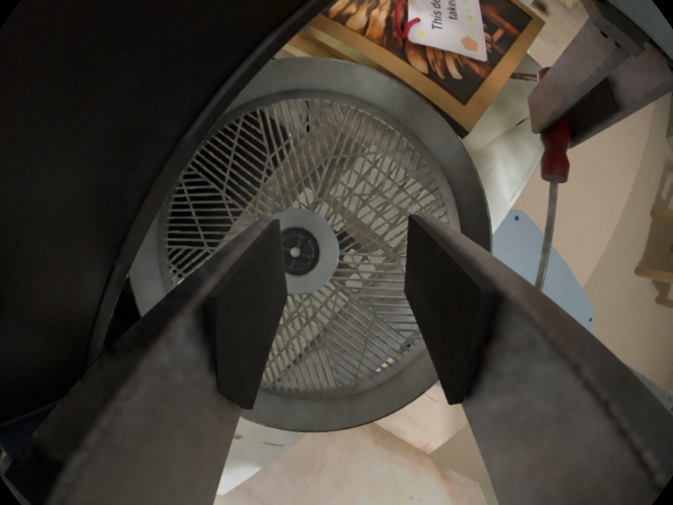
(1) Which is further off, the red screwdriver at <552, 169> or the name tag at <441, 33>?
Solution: the name tag
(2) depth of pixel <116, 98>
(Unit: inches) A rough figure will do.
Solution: 4 inches
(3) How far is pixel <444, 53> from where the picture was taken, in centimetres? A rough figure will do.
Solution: 21 centimetres
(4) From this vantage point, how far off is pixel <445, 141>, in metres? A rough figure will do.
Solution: 0.23 metres
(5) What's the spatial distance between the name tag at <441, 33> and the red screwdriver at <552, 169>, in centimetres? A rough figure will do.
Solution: 18 centimetres
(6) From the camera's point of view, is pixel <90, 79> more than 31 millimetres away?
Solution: yes
